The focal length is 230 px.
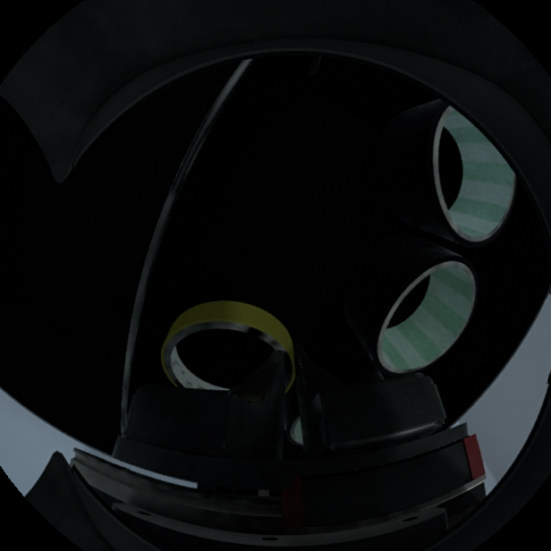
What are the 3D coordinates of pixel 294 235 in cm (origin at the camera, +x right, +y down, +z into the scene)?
(1.1, -2.4, 13.7)

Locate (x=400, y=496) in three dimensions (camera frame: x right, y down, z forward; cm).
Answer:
(1.7, 3.0, 1.8)

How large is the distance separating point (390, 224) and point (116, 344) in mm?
230

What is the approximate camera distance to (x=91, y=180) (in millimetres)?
109

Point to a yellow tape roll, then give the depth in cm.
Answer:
(239, 312), 12.2 cm

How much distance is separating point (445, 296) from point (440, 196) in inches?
3.72

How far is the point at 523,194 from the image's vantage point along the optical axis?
9.2 cm

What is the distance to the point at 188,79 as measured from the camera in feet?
0.31

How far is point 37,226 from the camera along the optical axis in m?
0.11

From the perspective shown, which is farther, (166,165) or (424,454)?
(166,165)

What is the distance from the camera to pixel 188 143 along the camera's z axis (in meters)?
0.04

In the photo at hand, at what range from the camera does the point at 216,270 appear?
14.1cm

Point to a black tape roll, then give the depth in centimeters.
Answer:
(417, 128), 8.2 centimeters

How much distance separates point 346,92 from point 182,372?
21.3 cm

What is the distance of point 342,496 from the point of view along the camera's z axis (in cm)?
2.0

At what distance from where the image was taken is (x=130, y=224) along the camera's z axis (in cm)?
12.3

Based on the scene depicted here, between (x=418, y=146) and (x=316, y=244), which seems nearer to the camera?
(x=418, y=146)

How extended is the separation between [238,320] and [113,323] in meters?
0.11

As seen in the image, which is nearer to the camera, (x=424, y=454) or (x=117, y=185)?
(x=424, y=454)
